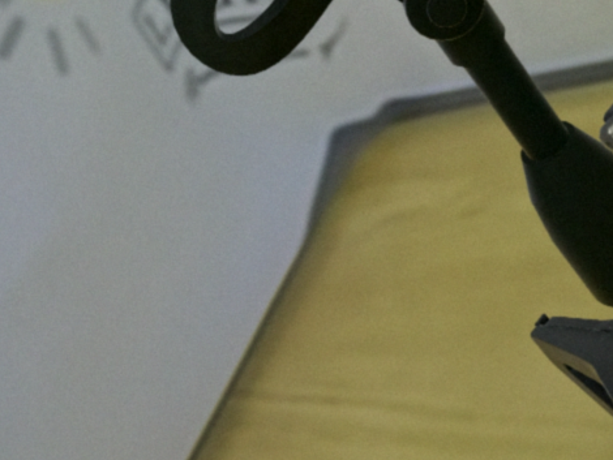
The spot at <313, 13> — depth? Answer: Approximately 23 cm.
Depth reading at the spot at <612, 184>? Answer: Approximately 26 cm.
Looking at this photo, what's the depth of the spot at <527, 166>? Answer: Approximately 26 cm.
